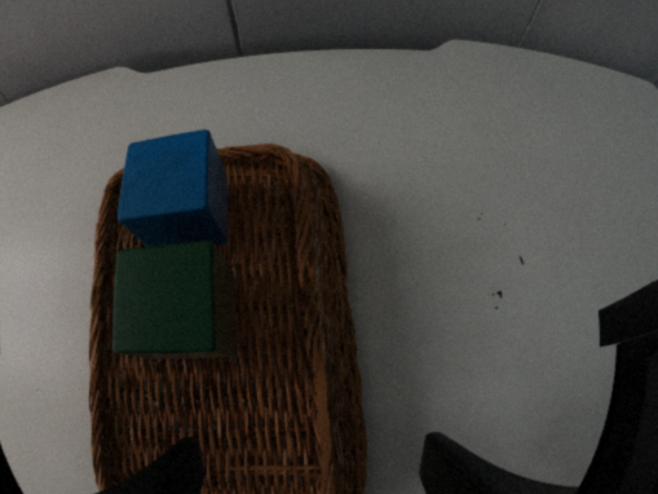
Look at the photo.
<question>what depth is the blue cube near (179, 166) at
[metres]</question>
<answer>Around 0.161 m.</answer>
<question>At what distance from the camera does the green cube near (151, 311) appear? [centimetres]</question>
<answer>I'd estimate 13.6 cm.</answer>
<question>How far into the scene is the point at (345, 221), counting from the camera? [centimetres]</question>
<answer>Around 28.4 cm.</answer>
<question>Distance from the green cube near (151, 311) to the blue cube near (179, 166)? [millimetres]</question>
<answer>Somewhere around 73 mm.</answer>
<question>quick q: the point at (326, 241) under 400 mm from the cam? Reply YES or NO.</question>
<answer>YES</answer>
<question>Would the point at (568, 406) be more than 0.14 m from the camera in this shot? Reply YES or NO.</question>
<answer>YES</answer>
